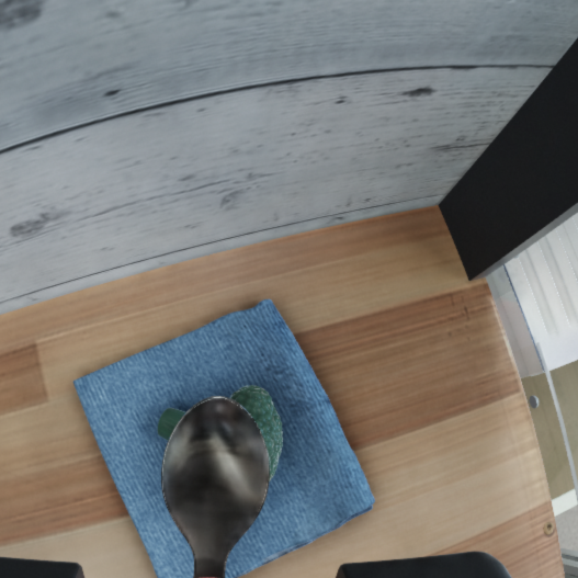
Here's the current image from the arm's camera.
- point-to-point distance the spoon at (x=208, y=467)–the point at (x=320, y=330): 4.3 inches
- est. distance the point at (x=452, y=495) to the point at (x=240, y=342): 4.9 inches
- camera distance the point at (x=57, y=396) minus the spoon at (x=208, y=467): 2.6 inches
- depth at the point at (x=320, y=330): 9.7 inches
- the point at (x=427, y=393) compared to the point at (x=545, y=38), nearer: the point at (x=545, y=38)
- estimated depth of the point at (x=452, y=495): 9.1 inches
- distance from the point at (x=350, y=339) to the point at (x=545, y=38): 6.2 inches
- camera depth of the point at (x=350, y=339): 9.7 inches
